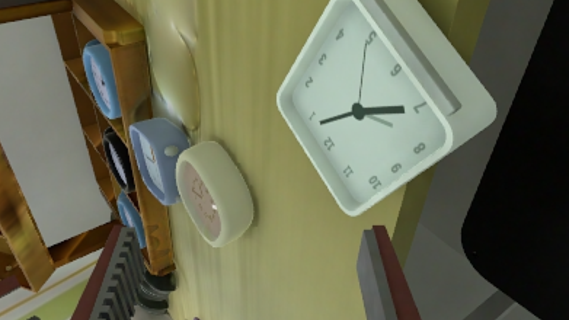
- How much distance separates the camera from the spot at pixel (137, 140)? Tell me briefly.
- 20.1 inches.
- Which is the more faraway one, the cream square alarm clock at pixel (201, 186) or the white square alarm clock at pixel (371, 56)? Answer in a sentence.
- That would be the cream square alarm clock.
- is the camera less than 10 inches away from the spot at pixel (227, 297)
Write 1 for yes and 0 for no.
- 0
